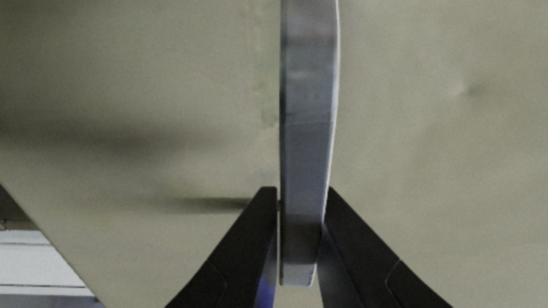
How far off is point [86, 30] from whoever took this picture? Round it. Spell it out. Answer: ten centimetres
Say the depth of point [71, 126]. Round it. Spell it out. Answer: thirteen centimetres
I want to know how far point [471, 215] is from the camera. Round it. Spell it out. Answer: sixteen centimetres
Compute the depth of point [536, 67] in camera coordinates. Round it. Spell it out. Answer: eleven centimetres
